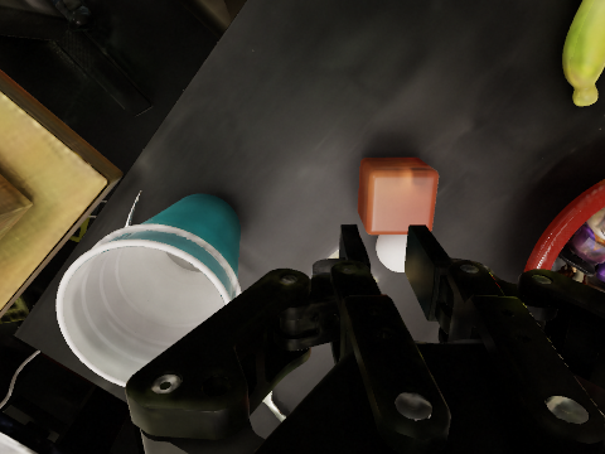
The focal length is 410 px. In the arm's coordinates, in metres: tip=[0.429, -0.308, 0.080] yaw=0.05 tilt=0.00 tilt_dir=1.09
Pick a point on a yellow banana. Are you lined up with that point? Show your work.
Yellow banana: at (589, 48)
Going straight down, the gripper lands at: (345, 158)
Offset right in the image ~ 0.152 m
Offset up in the image ~ 0.075 m
Image right, in the arm's axes = (cos(yaw), sin(yaw)) = (cos(0.05), sin(0.05)) = (0.999, 0.050)
Image up, in the arm's axes = (-sin(yaw), cos(yaw)) = (-0.050, 0.999)
Move = offset right * image right + offset up * image up = 0.152 * (0.999, 0.050) + 0.075 * (-0.050, 0.999) = (0.148, 0.083) m
Goal = tip + move = (0.429, -0.308) + (0.148, 0.083) = (0.577, -0.225) m
Length of the move = sqrt(0.148**2 + 0.083**2) = 0.170 m
Lined up (within 0.02 m)? 0.170 >= 0.02, so no
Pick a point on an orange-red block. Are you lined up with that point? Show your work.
Orange-red block: at (407, 203)
Going straight down, the gripper lands at: (345, 158)
Offset right in the image ~ 0.038 m
Offset up in the image ~ -0.021 m
Image right, in the arm's axes = (cos(yaw), sin(yaw)) = (cos(0.05), sin(0.05)) = (0.999, 0.050)
Image up, in the arm's axes = (-sin(yaw), cos(yaw)) = (-0.050, 0.999)
Move = offset right * image right + offset up * image up = 0.038 * (0.999, 0.050) + (-0.021) * (-0.050, 0.999) = (0.039, -0.019) m
Goal = tip + move = (0.429, -0.308) + (0.039, -0.019) = (0.468, -0.327) m
Length of the move = sqrt(0.039**2 + (-0.019)**2) = 0.043 m
Lined up (within 0.02 m)? 0.043 >= 0.02, so no
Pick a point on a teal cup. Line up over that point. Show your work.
Teal cup: at (193, 215)
Going straight down, the gripper lands at: (345, 158)
Offset right in the image ~ -0.105 m
Offset up in the image ~ -0.021 m
Image right, in the arm's axes = (cos(yaw), sin(yaw)) = (cos(0.05), sin(0.05)) = (0.999, 0.050)
Image up, in the arm's axes = (-sin(yaw), cos(yaw)) = (-0.050, 0.999)
Move = offset right * image right + offset up * image up = -0.105 * (0.999, 0.050) + (-0.021) * (-0.050, 0.999) = (-0.104, -0.026) m
Goal = tip + move = (0.429, -0.308) + (-0.104, -0.026) = (0.325, -0.334) m
Length of the move = sqrt((-0.104)**2 + (-0.026)**2) = 0.107 m
Lined up before the move (within 0.02 m)? 0.107 >= 0.02, so no
